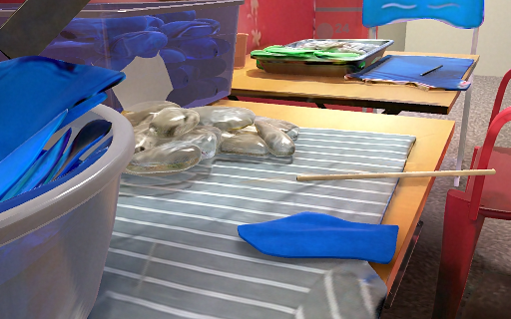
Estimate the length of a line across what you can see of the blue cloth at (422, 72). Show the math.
True span ~ 21.2 cm
Edges: (361, 70), (464, 74)
Span in pixels = sqrt((464 - 361)**2 + (74 - 70)**2) = 103 px
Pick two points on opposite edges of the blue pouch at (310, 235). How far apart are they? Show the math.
True span ~ 10.1 cm
Edges: (237, 231), (397, 240)
Span in pixels = sqrt((397 - 237)**2 + (240 - 231)**2) = 160 px
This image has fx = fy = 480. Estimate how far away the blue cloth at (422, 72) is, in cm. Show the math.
Distance from the camera = focal length * true span / span in pixels = 480 * 21.2 / 103 = 98.8 cm
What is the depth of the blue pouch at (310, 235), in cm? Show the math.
Distance from the camera = focal length * true span / span in pixels = 480 * 10.1 / 160 = 30.3 cm
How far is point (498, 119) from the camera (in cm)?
78.4
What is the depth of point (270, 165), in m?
0.443
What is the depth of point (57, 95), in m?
0.261
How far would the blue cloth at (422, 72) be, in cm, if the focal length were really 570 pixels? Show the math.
Distance from the camera = focal length * true span / span in pixels = 570 * 21.2 / 103 = 117.3 cm
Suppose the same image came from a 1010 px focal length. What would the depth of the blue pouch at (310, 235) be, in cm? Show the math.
Distance from the camera = focal length * true span / span in pixels = 1010 * 10.1 / 160 = 63.8 cm
